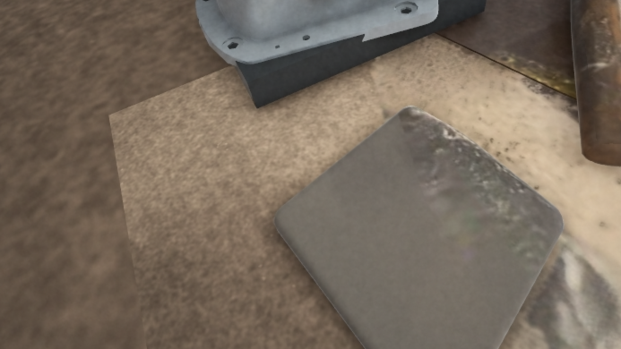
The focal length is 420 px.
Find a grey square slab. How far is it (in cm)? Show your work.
Position in the image: (478, 243)
Endpoints: (353, 148), (505, 335)
Apparent size = sqrt((505 - 353)^2 + (335 - 148)^2) = 241 px
Actual size: about 12.3 cm
Depth = focal length * actual size / apparent size = 420 * 12.3 / 241 = 21.4 cm
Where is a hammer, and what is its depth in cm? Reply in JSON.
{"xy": [598, 96], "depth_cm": 24.5}
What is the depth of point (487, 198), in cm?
22.3
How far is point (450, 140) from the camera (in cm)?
25.1
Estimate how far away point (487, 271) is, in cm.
19.8
